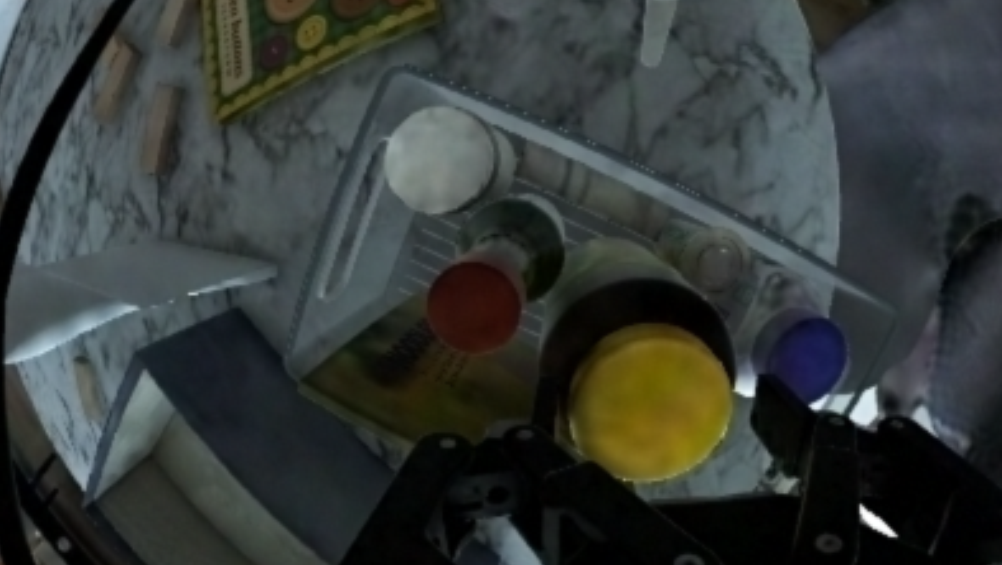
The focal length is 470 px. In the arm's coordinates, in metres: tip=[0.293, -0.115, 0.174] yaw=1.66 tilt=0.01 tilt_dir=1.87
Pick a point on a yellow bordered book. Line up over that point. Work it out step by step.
Yellow bordered book: at (255, 36)
Going straight down, the gripper lands at: (613, 297)
Gap right in the picture ~ -0.257 m
Gap up in the picture ~ 0.188 m
Picture right, in the arm's axes = (cos(yaw), sin(yaw)) = (cos(1.66), sin(1.66)) = (-0.089, 0.996)
Picture up, in the arm's axes = (-sin(yaw), cos(yaw)) = (-0.996, -0.089)
Move = gap right * picture right + gap up * picture up = -0.257 * (-0.089, 0.996) + 0.188 * (-0.996, -0.089) = (-0.164, -0.273) m
New position = tip + move = (0.293, -0.115) + (-0.164, -0.273) = (0.129, -0.388) m
Distance to move = sqrt((-0.164)**2 + (-0.273)**2) = 0.318 m
Lined up before moving (within 0.02 m)? 0.318 >= 0.02, so no
